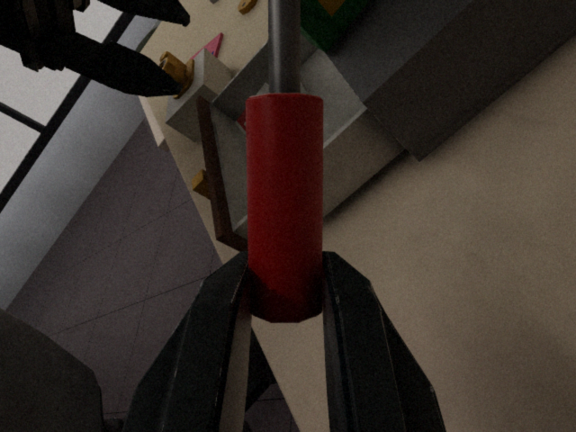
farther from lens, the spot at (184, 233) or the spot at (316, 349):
the spot at (184, 233)
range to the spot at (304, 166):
0.09 m
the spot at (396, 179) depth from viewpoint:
0.21 m
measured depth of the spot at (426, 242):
0.18 m
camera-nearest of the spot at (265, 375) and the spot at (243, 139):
the spot at (243, 139)
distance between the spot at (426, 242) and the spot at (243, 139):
0.18 m
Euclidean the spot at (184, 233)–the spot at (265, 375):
1.61 m
